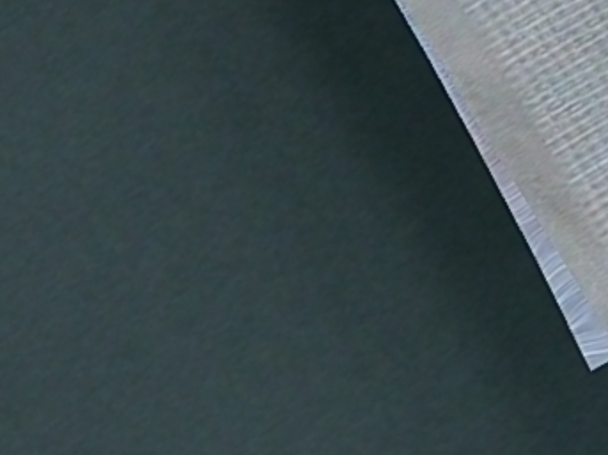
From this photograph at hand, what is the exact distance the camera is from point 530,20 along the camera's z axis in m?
1.934

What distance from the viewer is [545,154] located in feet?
6.309

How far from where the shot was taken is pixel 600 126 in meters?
1.918

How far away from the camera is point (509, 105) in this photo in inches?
75.99

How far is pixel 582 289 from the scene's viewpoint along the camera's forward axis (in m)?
1.910

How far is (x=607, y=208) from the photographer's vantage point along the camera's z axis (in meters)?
1.912
